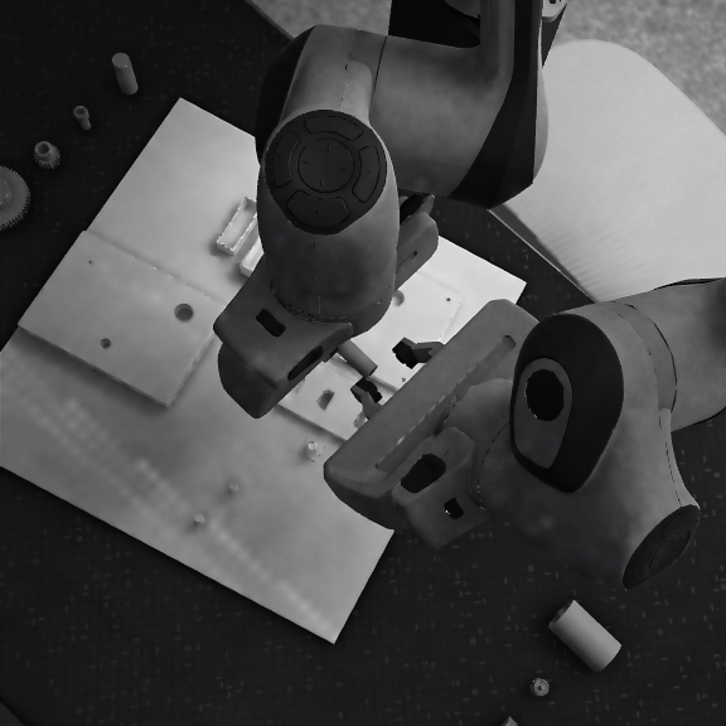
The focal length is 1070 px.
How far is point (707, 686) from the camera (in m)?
0.973
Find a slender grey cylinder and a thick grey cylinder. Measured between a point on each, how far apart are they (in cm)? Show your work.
Slender grey cylinder: pixel (356, 356), depth ≈ 87.6 cm
Thick grey cylinder: pixel (581, 643), depth ≈ 93.7 cm
Difference in the image plane ≈ 31.4 cm
Depth difference = 93.7 - 87.6 = 6.1 cm
Straight-line distance = √(difference in the image plane² + depth difference²) = √(31.4² + 6.1²) = 32.0 cm
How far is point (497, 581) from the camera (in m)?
0.972
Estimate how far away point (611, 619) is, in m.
0.977
